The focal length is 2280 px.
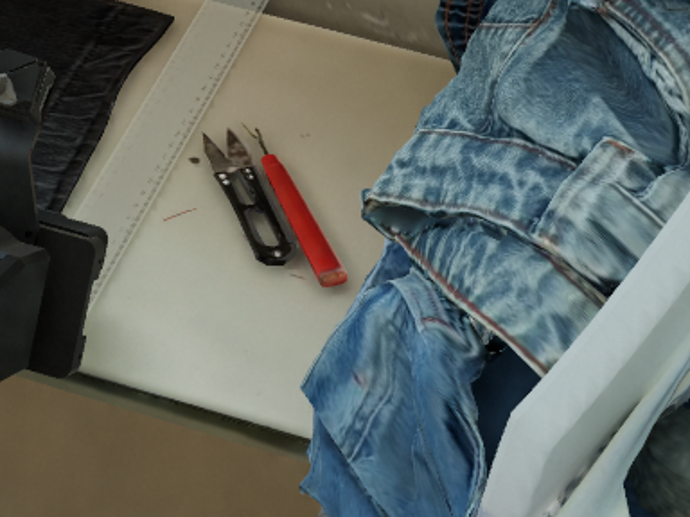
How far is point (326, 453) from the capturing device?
101.2 centimetres

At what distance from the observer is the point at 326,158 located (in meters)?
1.225

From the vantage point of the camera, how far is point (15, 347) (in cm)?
98.3

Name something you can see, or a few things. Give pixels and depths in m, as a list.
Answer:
- red seam ripper (317, 248): 1.161 m
- small black thread snips (234, 151): 1.220 m
- clear plastic ruler (164, 113): 1.239 m

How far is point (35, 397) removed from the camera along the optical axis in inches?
65.09

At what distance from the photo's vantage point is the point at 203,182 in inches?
47.49

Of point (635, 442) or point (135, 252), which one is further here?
point (135, 252)

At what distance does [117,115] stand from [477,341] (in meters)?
0.354

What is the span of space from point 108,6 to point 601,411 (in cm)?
57.0

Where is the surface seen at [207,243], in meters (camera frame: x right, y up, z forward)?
(-0.071, 0.008, 1.174)

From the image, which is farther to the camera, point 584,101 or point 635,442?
point 584,101

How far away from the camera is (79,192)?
1.195 meters

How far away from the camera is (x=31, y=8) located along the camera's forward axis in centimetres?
129.3

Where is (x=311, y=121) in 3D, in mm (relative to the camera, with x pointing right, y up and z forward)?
(-18, 75, 1245)

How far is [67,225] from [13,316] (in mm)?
75

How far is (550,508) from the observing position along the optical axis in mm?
825

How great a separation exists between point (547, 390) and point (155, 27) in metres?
0.548
